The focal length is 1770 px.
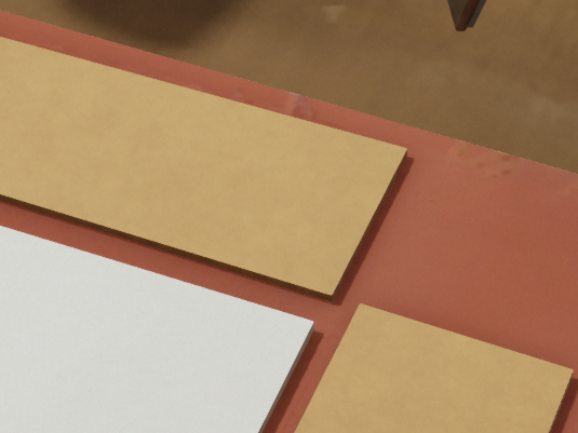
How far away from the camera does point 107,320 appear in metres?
0.513

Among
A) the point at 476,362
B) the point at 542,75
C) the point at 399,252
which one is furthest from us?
the point at 542,75

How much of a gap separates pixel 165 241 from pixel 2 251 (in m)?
0.049

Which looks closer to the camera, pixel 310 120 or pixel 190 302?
pixel 190 302

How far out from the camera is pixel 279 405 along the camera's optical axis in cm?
49.7

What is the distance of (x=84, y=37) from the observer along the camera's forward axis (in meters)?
0.601

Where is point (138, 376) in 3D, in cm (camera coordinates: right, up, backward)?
(-4.2, -4.5, -49.9)

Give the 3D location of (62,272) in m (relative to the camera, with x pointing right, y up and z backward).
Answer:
(-0.068, -0.017, -0.526)

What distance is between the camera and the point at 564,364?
1.655 feet

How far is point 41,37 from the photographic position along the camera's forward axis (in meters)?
0.602

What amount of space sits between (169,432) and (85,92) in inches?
5.49

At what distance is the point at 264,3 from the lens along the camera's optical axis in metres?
0.758

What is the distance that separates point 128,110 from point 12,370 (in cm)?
10.8

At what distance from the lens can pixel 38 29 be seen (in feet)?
1.983

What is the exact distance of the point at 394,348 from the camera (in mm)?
505

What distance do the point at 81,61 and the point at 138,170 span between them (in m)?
0.055

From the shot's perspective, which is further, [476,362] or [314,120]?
[314,120]

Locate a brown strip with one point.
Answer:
(72, 164)
